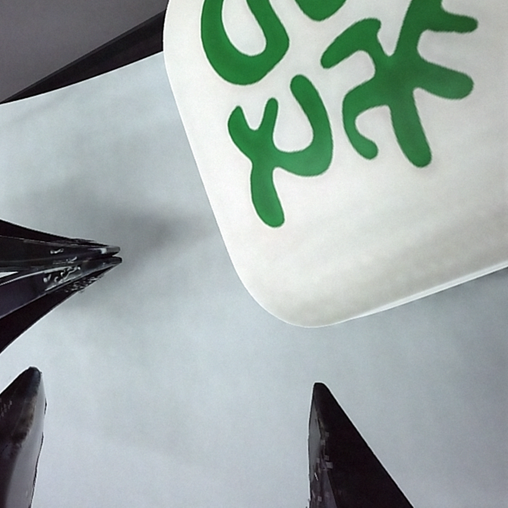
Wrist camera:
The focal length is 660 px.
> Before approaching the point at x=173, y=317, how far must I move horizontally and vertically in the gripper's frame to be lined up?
Left: 15 mm, then down: 81 mm
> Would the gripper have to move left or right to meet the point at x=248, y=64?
Right
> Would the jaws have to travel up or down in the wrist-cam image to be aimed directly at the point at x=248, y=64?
Up
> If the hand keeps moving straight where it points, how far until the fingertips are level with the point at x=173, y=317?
Roughly 122 mm
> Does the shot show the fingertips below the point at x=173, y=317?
Yes
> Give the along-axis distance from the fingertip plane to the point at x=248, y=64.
Roughly 41 mm
